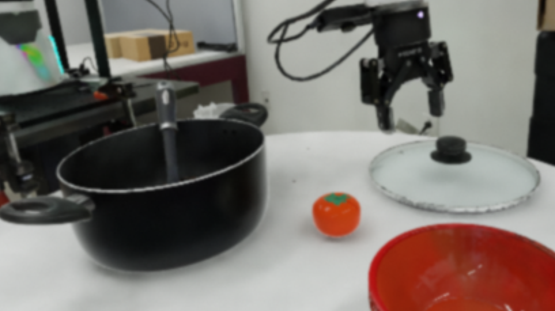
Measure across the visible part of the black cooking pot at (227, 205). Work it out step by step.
Physical size ≈ 23.6 cm
Edges: (35, 225), (267, 173)
Apparent size = √((267 − 35)² + (225 − 173)²) = 238 px
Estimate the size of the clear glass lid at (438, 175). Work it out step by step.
Physical size ≈ 24.4 cm
Edges: (368, 175), (539, 175)
Apparent size = 539 − 368 = 171 px
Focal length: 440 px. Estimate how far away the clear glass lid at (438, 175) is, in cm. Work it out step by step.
Depth = focal length × physical size ÷ apparent size = 440 × 24.4 ÷ 171 = 62.8 cm
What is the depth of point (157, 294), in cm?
45.0
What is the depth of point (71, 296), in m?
0.453
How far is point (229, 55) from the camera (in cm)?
223.1
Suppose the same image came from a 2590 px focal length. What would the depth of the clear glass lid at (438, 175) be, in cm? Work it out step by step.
Depth = focal length × physical size ÷ apparent size = 2590 × 24.4 ÷ 171 = 369.6 cm
